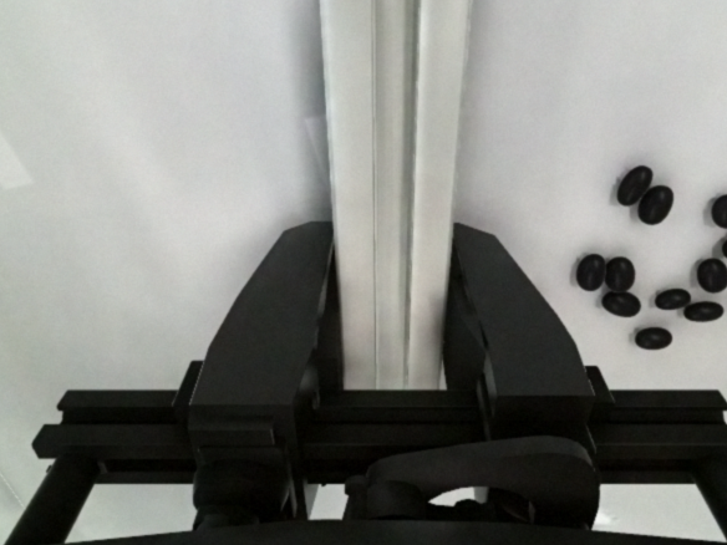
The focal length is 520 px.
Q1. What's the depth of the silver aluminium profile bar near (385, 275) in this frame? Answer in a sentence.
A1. The silver aluminium profile bar near (385, 275) sits 9.8 centimeters from the camera.

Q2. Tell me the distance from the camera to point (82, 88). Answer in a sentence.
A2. The image puts point (82, 88) at a depth of 9.8 centimeters.

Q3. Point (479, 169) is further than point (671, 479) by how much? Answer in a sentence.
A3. In this image, point (479, 169) is behind point (671, 479) by roughly 2.9 centimeters.

